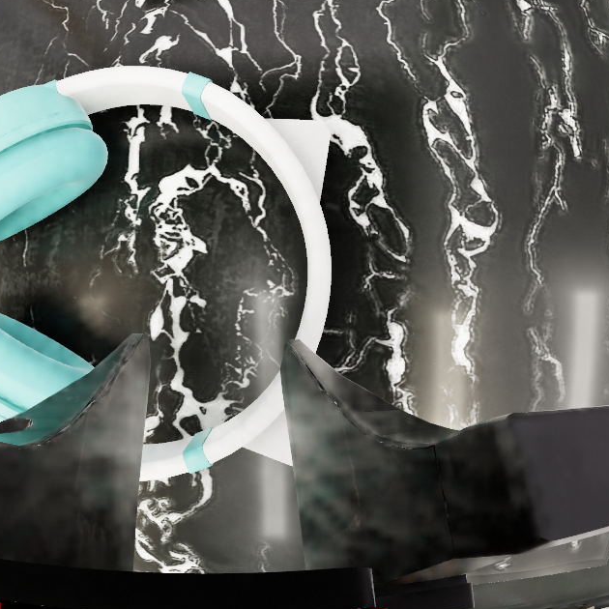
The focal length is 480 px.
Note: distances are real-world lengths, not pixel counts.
what is distance between the spot at column 246, row 88 and the spot at column 516, row 420 -> 8.6 inches.
I want the one farther from the camera, the spot at column 326, row 519 or the spot at column 555, row 419. -> The spot at column 326, row 519.
Tell me how far it is between the spot at column 204, row 497 and the spot at column 555, row 419. -> 8.5 inches.
distance camera the spot at column 478, row 391 -> 8.9 inches.
Where along the depth axis is the spot at column 516, row 420, counting from the camera? -> 1.6 inches.
